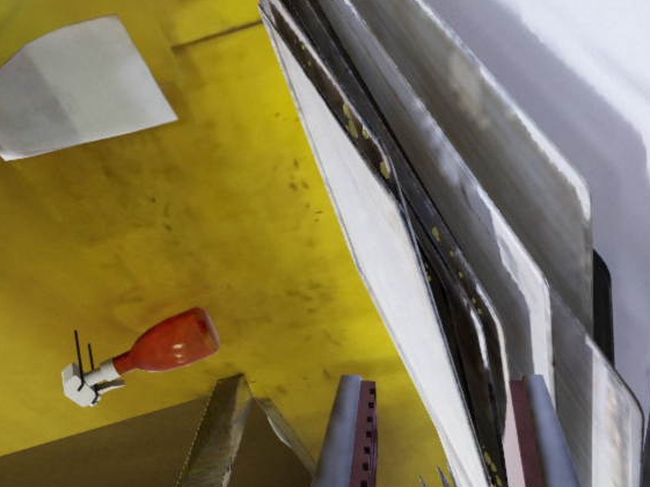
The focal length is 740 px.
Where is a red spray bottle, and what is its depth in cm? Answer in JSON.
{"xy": [177, 338], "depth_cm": 102.8}
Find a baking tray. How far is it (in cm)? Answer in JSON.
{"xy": [362, 189], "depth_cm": 47.1}
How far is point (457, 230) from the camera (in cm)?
41.4
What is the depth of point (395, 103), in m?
0.436
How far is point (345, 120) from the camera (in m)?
0.457
